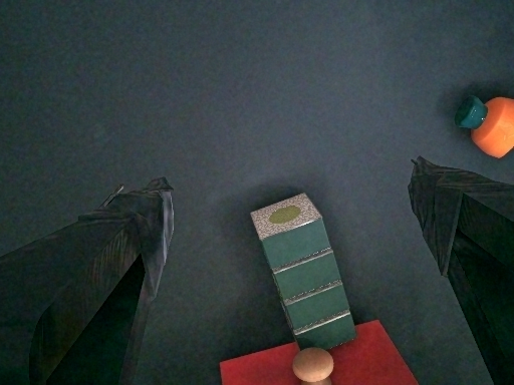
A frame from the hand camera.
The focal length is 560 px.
By how much should the gripper move forward to bring its tips level with the spot at [453, 80]?
(1) 318 millimeters
(2) 188 millimeters
2
By how much should the gripper move forward to bring its tips level with the spot at [353, 94]?
(1) 177 millimeters
(2) 96 millimeters
1
By how much should the gripper move forward to bring its tips level with the spot at [245, 350]?
(1) 21 millimeters
(2) 38 millimeters
(3) 68 millimeters
(4) 124 millimeters
4
